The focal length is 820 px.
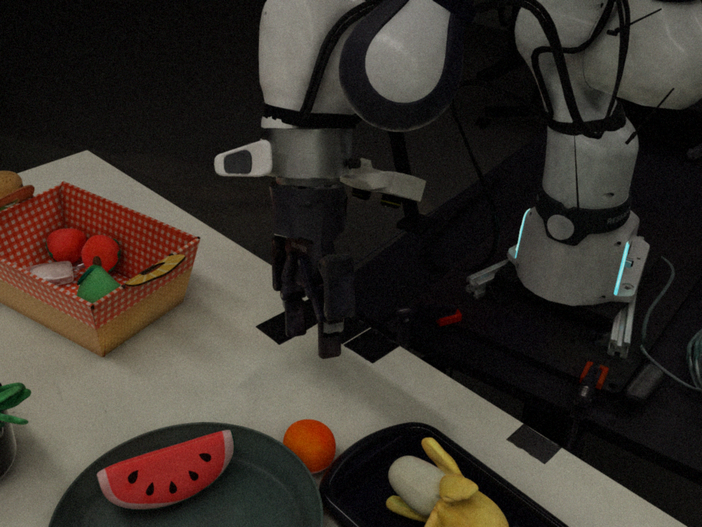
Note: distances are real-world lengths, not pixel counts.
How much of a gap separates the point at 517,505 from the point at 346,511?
0.165 m

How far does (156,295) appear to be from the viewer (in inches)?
40.43

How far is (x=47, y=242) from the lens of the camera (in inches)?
44.43

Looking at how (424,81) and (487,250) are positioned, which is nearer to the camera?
(424,81)

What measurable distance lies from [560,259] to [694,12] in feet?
1.129

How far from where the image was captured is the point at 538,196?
108.4cm

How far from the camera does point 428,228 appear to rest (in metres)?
1.341

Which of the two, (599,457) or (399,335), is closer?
(399,335)

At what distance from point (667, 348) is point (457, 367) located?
283mm

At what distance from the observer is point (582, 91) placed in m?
0.988

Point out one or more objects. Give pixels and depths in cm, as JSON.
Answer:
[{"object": "pineapple", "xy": [6, 401], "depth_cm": 78.5}, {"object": "red watermelon slice", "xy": [144, 483], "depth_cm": 77.1}, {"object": "peeled banana", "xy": [428, 497], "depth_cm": 76.0}]

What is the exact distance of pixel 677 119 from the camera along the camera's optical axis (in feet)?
5.095

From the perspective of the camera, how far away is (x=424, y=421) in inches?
36.02

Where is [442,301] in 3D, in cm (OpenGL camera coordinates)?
(13.0, -5.3, -116.0)

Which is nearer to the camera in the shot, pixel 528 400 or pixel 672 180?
pixel 528 400

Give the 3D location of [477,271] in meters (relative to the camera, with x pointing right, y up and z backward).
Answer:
(0.189, -0.012, -1.222)

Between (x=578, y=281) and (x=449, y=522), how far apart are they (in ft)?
1.466

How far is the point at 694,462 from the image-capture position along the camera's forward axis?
93.0 cm
